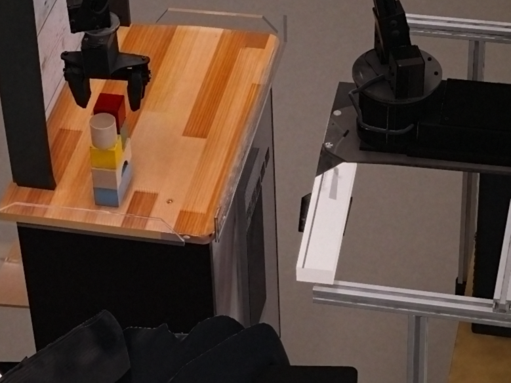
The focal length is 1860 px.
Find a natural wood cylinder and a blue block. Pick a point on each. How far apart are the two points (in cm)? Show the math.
Natural wood cylinder: at (102, 134), depth ≈ 206.9 cm
Blue block: at (102, 195), depth ≈ 213.0 cm
Offset in the image plane ≈ 6.8 cm
Depth offset = 213.0 − 206.9 = 6.1 cm
Distance = √(offset in the image plane² + depth offset²) = √(6.8² + 6.1²) = 9.1 cm
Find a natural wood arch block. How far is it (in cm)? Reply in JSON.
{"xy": [99, 178], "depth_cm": 211.2}
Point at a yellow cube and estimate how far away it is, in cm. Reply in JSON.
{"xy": [96, 157], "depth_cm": 209.4}
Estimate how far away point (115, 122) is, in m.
2.07
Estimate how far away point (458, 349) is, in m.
2.44
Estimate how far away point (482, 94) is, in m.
2.15
